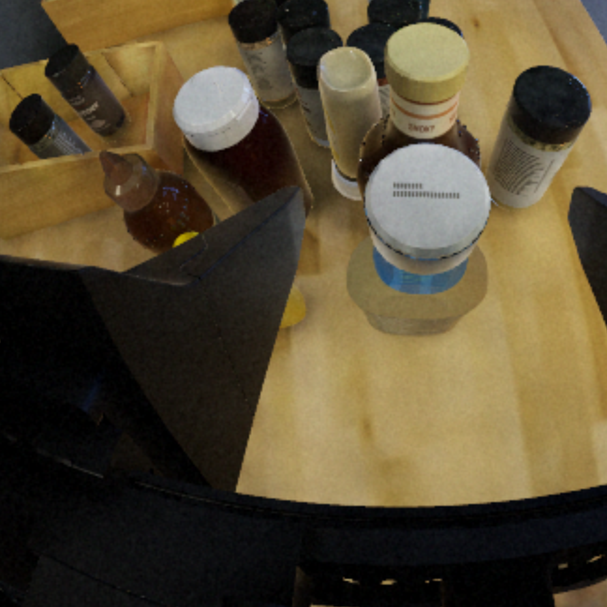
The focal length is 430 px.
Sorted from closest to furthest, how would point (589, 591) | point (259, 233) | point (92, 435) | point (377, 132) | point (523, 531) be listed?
1. point (523, 531)
2. point (92, 435)
3. point (259, 233)
4. point (377, 132)
5. point (589, 591)

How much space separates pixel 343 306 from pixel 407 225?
0.710 ft

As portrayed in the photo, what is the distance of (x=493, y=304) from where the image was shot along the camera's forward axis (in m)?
0.31

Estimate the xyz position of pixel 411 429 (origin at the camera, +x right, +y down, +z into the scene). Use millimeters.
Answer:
(76, 99, 309)

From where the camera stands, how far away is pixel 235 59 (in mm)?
428

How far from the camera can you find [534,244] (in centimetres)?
31.5

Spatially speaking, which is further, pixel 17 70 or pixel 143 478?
pixel 17 70

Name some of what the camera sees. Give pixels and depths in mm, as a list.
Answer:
- black capped spice jar (531,171): 255 mm
- condiment bottle (428,306): 197 mm

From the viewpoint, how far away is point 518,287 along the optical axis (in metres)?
0.31

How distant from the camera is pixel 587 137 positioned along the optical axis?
0.32 m

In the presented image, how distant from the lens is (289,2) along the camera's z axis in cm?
28.8

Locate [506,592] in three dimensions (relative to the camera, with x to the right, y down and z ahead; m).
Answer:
(0.017, 0.031, 0.033)

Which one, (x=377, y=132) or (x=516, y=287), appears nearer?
(x=377, y=132)

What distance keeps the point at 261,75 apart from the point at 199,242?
0.33 m

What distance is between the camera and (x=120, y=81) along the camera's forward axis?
410mm

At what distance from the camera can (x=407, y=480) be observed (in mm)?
302

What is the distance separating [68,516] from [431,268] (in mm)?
123

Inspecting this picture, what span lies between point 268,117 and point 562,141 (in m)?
0.19
